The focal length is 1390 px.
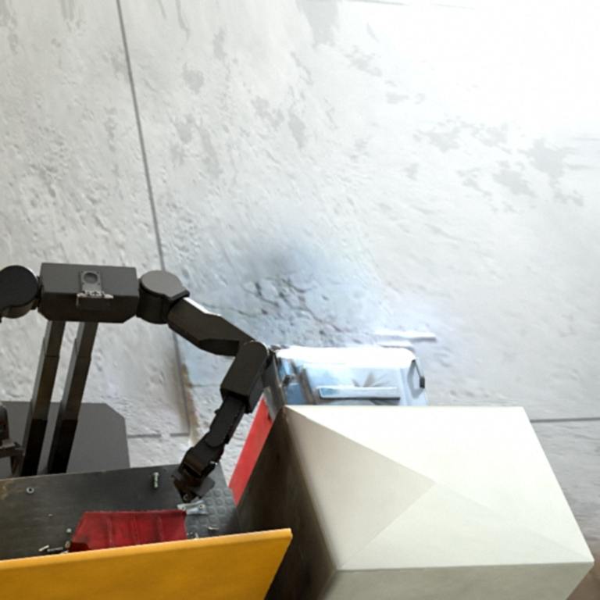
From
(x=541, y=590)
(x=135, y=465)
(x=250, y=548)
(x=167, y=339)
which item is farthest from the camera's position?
(x=167, y=339)

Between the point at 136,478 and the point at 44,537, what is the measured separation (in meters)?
0.315

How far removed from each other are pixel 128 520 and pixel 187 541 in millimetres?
273

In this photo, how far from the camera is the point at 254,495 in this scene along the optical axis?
380.3 centimetres

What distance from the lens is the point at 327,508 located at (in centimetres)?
342.0

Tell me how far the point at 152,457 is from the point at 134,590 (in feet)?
5.640

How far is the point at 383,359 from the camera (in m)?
4.473

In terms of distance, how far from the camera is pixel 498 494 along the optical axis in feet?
11.776

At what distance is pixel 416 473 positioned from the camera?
3567 mm

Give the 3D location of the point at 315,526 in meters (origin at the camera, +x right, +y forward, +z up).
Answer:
(0.037, 3.414, -0.556)

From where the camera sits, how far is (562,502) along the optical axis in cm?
362.6

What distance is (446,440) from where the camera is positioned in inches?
144.40

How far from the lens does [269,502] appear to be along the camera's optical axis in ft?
12.124

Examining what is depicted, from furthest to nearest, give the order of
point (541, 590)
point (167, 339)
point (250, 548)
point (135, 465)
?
point (167, 339) → point (135, 465) → point (541, 590) → point (250, 548)

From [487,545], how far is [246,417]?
77.17 inches

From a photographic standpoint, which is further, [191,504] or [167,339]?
[167,339]

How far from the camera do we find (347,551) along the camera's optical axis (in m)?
3.348

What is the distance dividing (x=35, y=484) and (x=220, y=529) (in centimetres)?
50.4

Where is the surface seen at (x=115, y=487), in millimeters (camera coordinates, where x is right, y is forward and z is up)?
(-495, 3719, -503)

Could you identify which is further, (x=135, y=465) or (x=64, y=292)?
(x=135, y=465)

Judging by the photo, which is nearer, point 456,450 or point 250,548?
point 250,548

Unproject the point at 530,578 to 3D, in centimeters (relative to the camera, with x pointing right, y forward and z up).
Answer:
(58.6, 352.2, -70.7)

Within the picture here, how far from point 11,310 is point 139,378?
161.5cm
